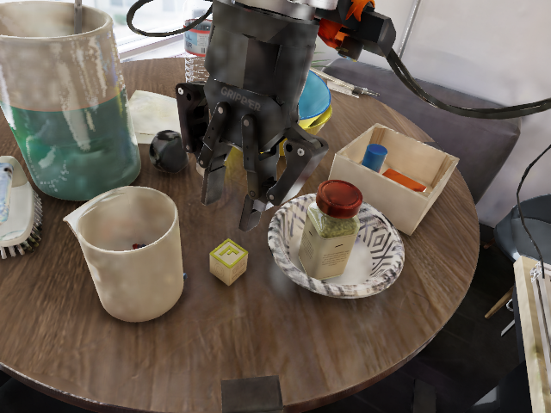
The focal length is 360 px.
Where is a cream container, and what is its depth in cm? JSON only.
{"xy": [120, 287], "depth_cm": 29.3}
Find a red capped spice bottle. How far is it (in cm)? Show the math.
Location: (327, 231)
Opposite edges: (302, 235), (351, 252)
Size in the image = sqrt((351 - 302)^2 + (252 - 235)^2) = 52 px
Actual size: about 5.3 cm
Distance from the camera = focal length * actual size / size in the image = 360 * 5.3 / 52 = 36.7 cm
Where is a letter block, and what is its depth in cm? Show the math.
Location: (223, 266)
Opposite edges: (214, 275), (241, 247)
Size in the image = sqrt((241 - 214)^2 + (275 - 247)^2) = 39 px
Actual size: about 4.2 cm
Distance from the camera = focal length * actual size / size in the image = 360 * 4.2 / 39 = 38.8 cm
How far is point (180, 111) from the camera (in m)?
0.30
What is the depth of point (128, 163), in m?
0.46
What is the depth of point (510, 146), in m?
1.50
